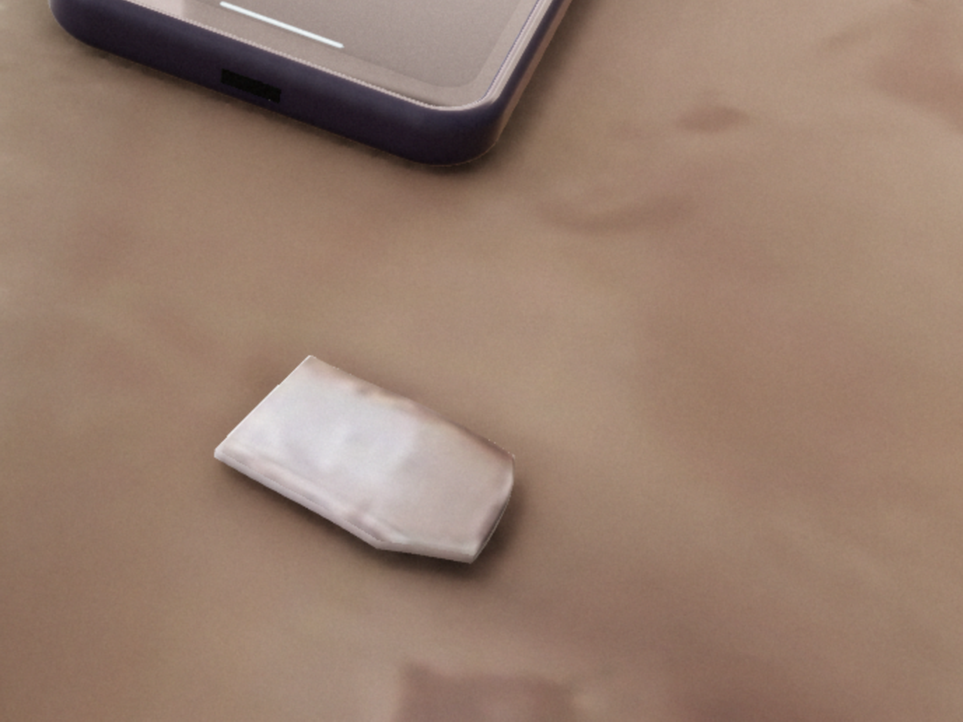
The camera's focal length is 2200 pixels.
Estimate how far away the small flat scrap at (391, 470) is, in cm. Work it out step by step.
Real size ≈ 4.1 cm
Edge pixels: (264, 399), (495, 529)
Apparent size = √((495 - 264)² + (529 - 399)²) = 265 px
Depth = focal length × real size / apparent size = 2200 × 4.1 / 265 = 34.0 cm
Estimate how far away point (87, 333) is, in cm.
33.5
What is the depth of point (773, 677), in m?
0.321
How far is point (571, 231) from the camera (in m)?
0.382
